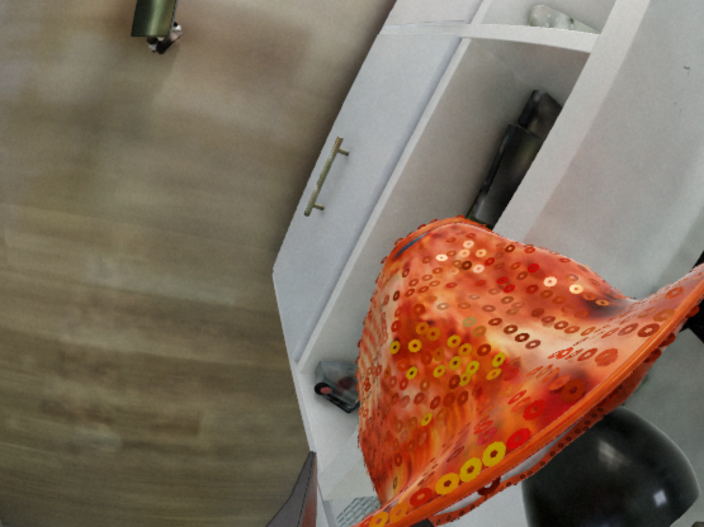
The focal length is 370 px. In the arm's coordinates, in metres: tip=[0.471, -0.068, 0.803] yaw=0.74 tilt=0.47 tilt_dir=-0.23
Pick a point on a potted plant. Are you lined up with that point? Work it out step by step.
Potted plant: at (618, 511)
Spot straight below the gripper: (257, 122)
Offset right in the image ≈ 0.258 m
Offset up in the image ≈ -0.191 m
Image right, in the arm's axes = (cos(yaw), sin(yaw)) = (cos(0.74), sin(0.74)) = (0.738, 0.674)
Image up, in the arm's axes = (-sin(yaw), cos(yaw)) = (-0.674, 0.738)
Move = offset right * image right + offset up * image up = 0.258 * (0.738, 0.674) + (-0.191) * (-0.674, 0.738) = (0.319, 0.033) m
Target = tip + move = (0.471, -0.068) + (0.319, 0.033) = (0.790, -0.035) m
Length of the move = sqrt(0.319^2 + 0.033^2) = 0.321 m
Lined up (within 0.02 m)? 0.321 >= 0.02, so no
